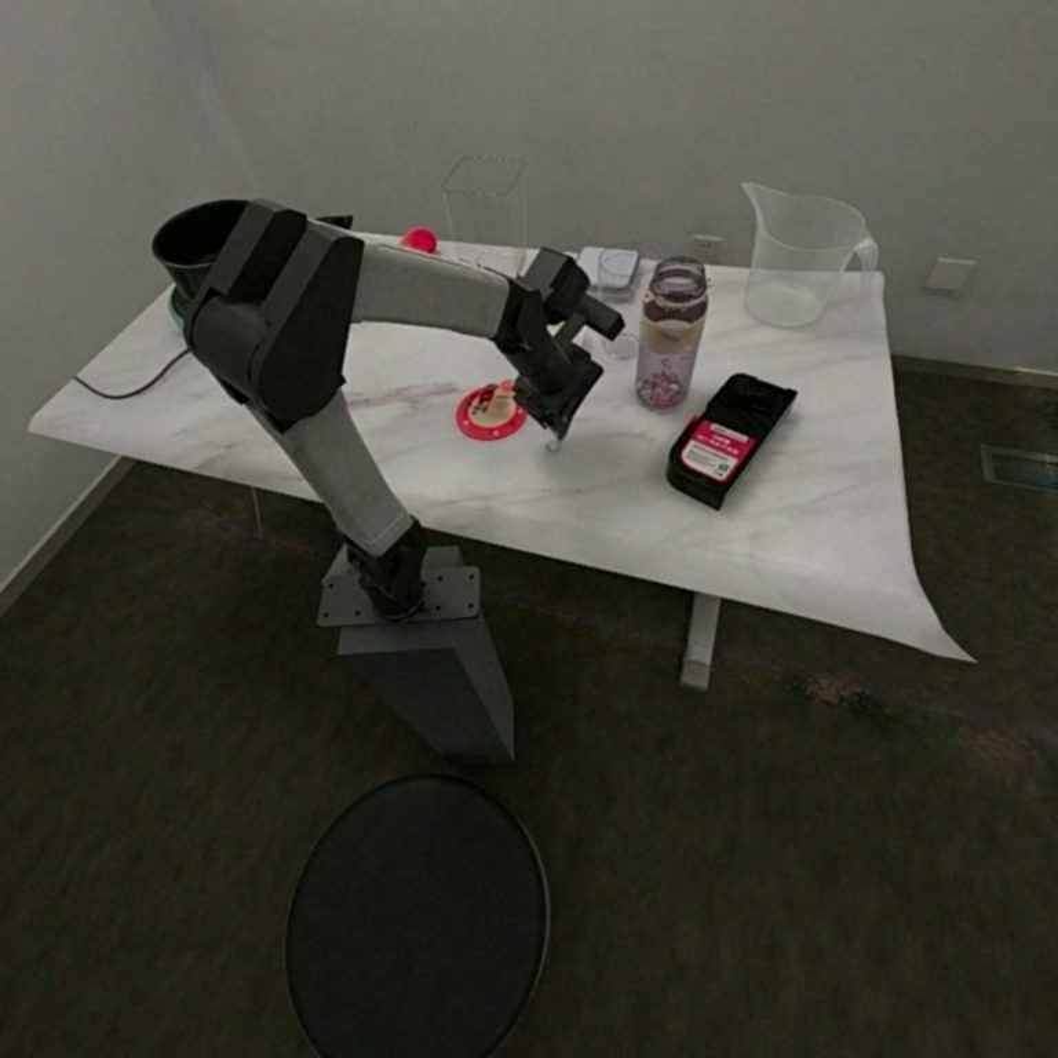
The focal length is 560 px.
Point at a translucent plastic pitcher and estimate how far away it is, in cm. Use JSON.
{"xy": [809, 233], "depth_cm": 90.0}
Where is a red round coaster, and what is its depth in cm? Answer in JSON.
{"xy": [484, 419], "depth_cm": 84.4}
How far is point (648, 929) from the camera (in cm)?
107.0
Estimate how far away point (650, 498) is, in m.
0.745
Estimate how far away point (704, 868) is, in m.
1.117
